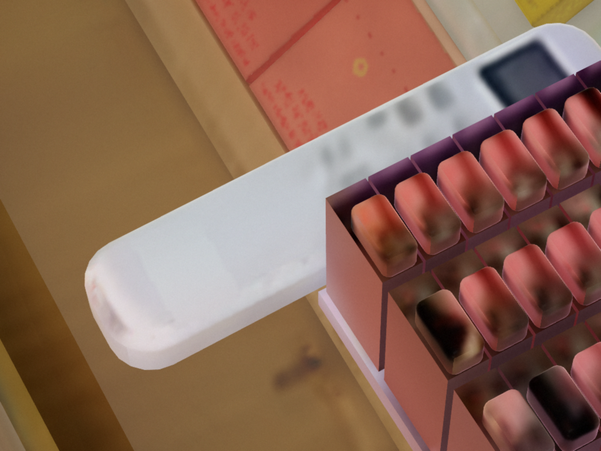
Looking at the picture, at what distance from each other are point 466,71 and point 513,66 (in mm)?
12

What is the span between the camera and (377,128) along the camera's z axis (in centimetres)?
54.3

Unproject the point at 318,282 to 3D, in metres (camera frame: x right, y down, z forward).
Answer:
(0.004, 0.014, 0.535)

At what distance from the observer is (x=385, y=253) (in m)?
0.472

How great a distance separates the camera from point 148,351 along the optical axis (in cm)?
51.9

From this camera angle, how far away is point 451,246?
482 millimetres

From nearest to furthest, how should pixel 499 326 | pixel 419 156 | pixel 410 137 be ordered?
pixel 499 326 < pixel 419 156 < pixel 410 137

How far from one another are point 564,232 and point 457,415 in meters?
0.046

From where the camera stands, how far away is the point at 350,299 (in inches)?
20.13

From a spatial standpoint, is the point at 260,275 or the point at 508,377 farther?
the point at 260,275

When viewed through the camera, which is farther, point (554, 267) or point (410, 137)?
point (410, 137)

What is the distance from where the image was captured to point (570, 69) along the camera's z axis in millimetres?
549

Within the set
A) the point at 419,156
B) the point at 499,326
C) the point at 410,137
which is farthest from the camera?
the point at 410,137

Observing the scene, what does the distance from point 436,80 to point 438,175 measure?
71 millimetres

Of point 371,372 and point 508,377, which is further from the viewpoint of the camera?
point 371,372

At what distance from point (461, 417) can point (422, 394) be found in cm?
2.2

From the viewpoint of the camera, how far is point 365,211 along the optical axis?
1.564 feet

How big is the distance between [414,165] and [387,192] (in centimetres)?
1.0

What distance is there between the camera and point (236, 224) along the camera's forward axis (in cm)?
53.1

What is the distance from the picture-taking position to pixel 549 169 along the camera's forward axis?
1.591 feet

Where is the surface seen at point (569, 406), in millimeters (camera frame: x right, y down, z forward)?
(56, 38, 453)

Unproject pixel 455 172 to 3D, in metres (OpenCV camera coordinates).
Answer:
(0.034, -0.012, 0.481)

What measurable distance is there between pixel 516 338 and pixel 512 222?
0.032m
